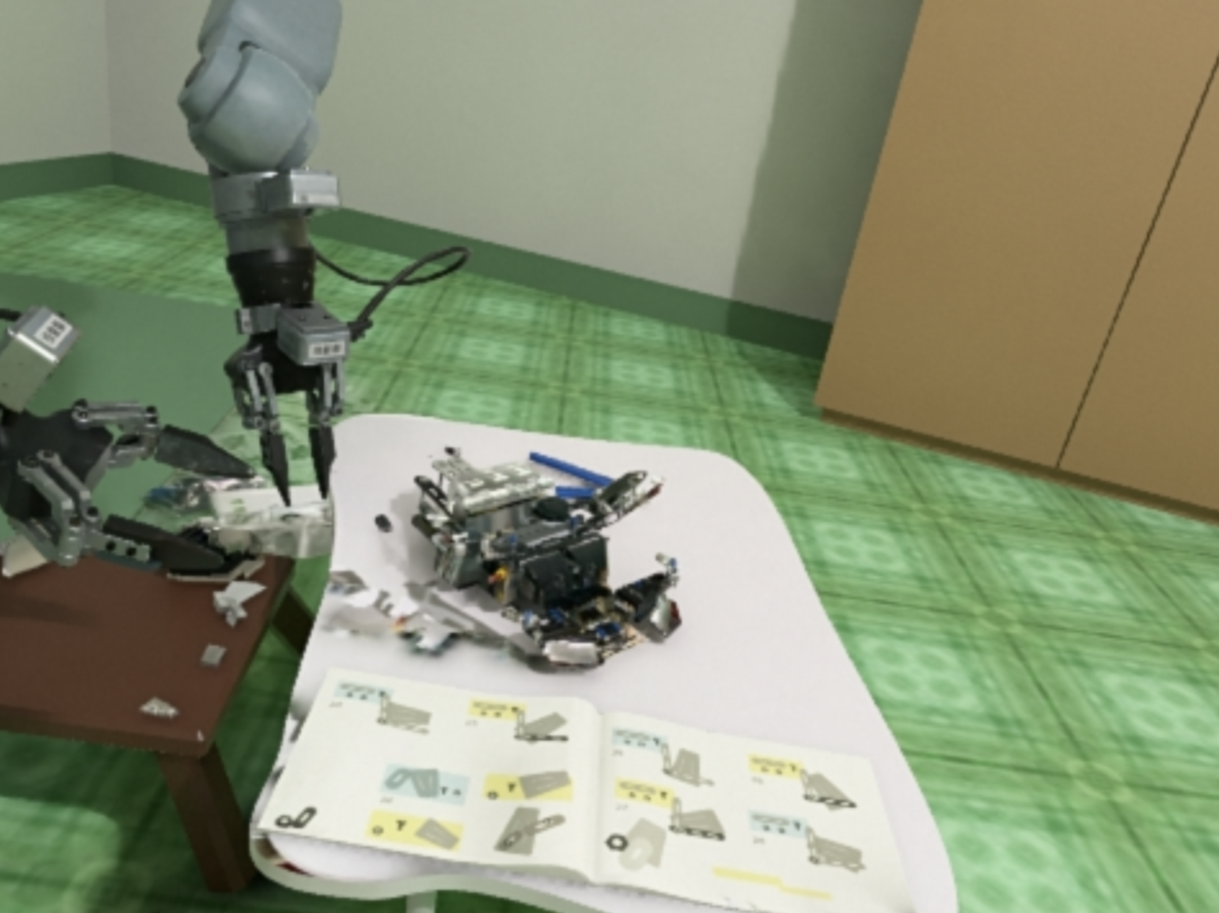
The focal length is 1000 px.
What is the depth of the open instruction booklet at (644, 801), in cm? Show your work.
Real span: about 35.5 cm
Endpoints: (295, 743), (894, 844)
Apparent span = sqrt((894 - 295)^2 + (844 - 743)^2) = 607 px
Depth = focal length * real span / apparent span = 1000 * 35.5 / 607 = 58.5 cm
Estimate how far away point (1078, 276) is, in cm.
170.0
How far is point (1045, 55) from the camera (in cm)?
160.5
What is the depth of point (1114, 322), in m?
1.71
